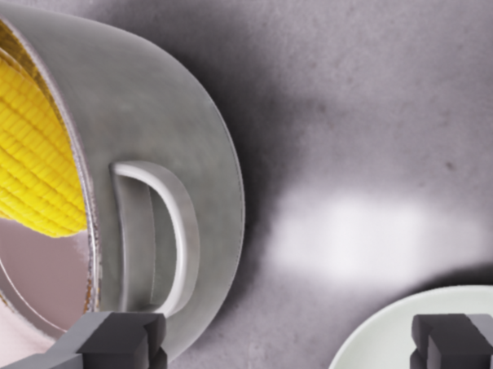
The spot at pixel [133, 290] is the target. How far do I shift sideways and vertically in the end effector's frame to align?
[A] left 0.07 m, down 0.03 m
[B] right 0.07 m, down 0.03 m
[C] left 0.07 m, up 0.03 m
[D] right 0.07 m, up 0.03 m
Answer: A
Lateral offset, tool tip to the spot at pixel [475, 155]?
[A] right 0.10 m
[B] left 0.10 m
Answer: A
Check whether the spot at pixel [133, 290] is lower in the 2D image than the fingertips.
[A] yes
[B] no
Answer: B
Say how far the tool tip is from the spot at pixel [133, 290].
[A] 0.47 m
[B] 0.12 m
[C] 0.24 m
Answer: B
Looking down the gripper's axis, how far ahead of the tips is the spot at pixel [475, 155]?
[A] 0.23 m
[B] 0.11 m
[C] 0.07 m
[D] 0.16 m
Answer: D
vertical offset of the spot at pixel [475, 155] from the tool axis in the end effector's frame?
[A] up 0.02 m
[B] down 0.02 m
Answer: A
